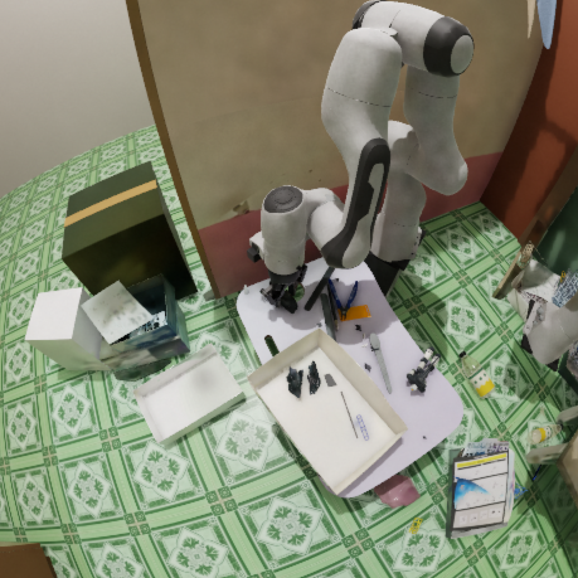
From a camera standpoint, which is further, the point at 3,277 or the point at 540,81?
the point at 3,277

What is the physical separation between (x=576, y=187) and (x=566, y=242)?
295 millimetres

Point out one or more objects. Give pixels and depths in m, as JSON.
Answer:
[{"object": "white carton", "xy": [63, 323], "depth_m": 0.730}, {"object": "empty white box lid", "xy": [202, 378], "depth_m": 0.932}, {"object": "open blue box", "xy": [136, 317], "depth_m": 0.843}, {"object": "large white box lid", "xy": [316, 419], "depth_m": 0.622}, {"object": "large dark olive carton", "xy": [119, 209], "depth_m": 0.791}]

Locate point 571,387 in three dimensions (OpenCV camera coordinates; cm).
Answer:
(124.0, 44.4, 83.3)

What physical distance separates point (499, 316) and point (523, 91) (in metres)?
1.048

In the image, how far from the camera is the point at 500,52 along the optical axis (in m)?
0.630

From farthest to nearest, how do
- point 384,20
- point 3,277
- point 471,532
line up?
point 3,277
point 471,532
point 384,20

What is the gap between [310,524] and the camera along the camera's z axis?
26.72 inches

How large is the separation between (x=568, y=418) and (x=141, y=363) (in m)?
1.619

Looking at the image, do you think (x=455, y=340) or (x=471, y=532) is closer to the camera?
(x=471, y=532)

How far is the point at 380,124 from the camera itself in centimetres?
38.3

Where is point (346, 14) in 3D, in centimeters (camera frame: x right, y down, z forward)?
(13.3, -60.7, 44.8)

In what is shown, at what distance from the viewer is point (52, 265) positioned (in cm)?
120.8

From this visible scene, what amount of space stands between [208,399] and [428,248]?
1.104 metres

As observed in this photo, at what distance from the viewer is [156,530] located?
0.640m

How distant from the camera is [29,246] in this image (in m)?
1.293

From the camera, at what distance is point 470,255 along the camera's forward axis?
1.225m

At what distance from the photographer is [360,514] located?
690 millimetres
